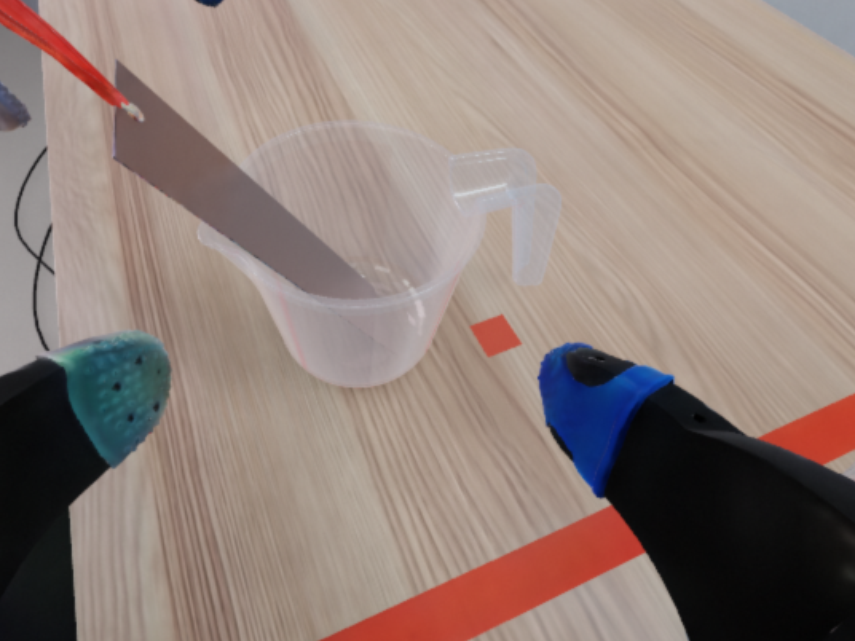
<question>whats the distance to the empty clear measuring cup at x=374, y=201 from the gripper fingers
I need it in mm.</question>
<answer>114</answer>
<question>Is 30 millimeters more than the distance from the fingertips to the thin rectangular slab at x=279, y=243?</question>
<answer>No</answer>
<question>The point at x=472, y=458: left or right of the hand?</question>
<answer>right</answer>
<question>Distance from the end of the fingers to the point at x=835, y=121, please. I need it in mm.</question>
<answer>416</answer>
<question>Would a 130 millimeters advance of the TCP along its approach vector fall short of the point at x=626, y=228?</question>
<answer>Yes</answer>
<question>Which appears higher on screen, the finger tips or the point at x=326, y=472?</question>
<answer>The finger tips</answer>
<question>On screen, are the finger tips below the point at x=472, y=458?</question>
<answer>No</answer>
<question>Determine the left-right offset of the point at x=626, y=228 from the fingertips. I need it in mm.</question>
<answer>148 to the right</answer>
